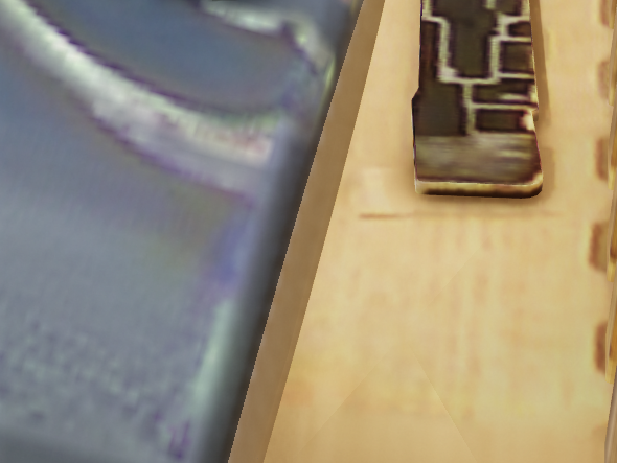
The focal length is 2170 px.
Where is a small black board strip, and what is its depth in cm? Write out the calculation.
Position in the image: (496, 143)
Edges: (418, 72), (535, 68)
Size in pixels = √((535 - 418)² + (72 - 68)²) = 117 px
Real size ≈ 2.2 cm
Depth = focal length × real size / size in pixels = 2170 × 2.2 / 117 = 40.8 cm
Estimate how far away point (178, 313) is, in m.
0.208
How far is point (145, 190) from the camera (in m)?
0.211
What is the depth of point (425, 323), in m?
0.355
